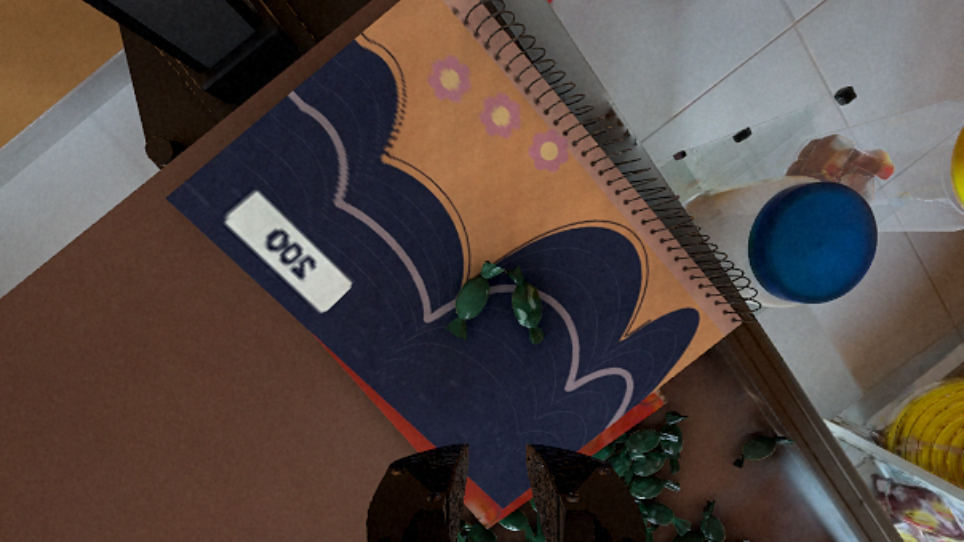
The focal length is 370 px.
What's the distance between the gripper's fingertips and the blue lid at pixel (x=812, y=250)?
37.1 cm.

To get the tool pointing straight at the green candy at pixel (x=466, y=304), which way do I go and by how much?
Left 1.7 cm; up 7.6 cm.

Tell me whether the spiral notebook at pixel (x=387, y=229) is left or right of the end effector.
Left.

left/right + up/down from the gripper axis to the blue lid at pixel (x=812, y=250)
Right 30.8 cm; up 13.0 cm.

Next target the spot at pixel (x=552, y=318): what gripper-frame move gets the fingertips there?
Right 3.5 cm; up 6.8 cm; forward 3.7 cm.

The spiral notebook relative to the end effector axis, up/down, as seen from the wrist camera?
Up 12.0 cm.

